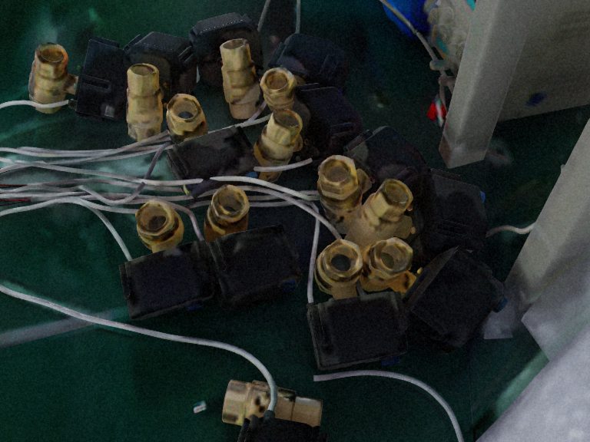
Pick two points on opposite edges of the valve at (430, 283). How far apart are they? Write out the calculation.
Actual size: about 8.6 cm
Edge pixels: (390, 238), (474, 331)
Size in pixels = sqrt((474 - 390)^2 + (331 - 238)^2) = 125 px
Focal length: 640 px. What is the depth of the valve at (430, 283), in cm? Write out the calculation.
Depth = focal length * actual size / size in pixels = 640 * 8.6 / 125 = 44.0 cm
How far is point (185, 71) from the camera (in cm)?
59.0
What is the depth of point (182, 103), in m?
0.560
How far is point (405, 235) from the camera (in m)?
0.510
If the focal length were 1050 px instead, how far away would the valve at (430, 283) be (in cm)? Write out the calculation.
Depth = focal length * actual size / size in pixels = 1050 * 8.6 / 125 = 72.2 cm
